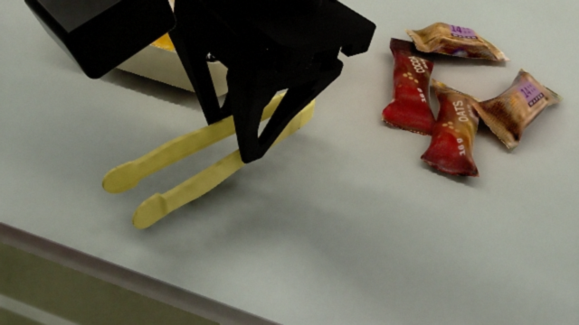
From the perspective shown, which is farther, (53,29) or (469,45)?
(469,45)

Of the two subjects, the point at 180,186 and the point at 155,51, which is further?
the point at 155,51

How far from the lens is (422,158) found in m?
0.343

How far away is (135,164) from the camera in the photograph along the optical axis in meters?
0.281

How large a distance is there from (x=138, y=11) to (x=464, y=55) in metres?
0.322

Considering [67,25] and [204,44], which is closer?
[67,25]

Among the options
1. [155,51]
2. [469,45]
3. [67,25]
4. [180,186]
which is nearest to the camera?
[67,25]

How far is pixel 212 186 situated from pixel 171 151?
33 millimetres

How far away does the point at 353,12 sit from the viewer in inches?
9.95

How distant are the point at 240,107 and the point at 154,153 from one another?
0.230 ft

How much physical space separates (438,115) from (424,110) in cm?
1.1

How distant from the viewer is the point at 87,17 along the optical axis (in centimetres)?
17.6

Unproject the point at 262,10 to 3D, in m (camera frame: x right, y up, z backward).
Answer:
(-0.012, 0.070, -0.227)

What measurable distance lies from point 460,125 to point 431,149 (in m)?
0.032

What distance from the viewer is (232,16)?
225 millimetres

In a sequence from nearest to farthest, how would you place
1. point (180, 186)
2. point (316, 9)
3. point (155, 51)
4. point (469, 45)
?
point (316, 9) → point (180, 186) → point (155, 51) → point (469, 45)

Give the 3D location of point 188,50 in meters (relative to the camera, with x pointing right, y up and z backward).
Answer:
(-0.054, 0.060, -0.263)

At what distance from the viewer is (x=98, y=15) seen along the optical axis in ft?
0.577

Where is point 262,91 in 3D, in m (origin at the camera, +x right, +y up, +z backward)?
(-0.013, 0.033, -0.233)

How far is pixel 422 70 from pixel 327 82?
6.07 inches

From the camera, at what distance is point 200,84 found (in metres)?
0.283

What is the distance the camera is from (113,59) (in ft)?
0.615

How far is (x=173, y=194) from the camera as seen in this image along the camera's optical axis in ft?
0.886
